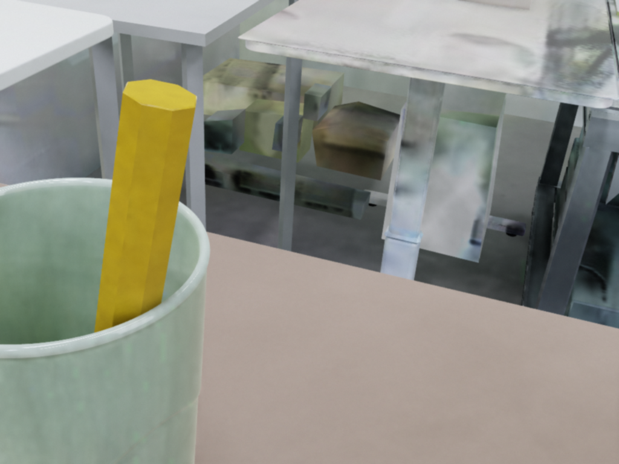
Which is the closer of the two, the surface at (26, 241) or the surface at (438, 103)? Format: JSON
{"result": "surface at (26, 241)"}

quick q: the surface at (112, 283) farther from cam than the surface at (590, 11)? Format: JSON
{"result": false}

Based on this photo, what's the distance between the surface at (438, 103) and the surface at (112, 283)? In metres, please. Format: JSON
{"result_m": 1.15}

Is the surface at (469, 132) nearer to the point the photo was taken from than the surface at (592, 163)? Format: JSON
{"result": false}

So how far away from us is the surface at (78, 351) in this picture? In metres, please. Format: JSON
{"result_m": 0.17}

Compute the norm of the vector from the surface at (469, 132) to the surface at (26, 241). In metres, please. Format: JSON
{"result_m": 1.49}

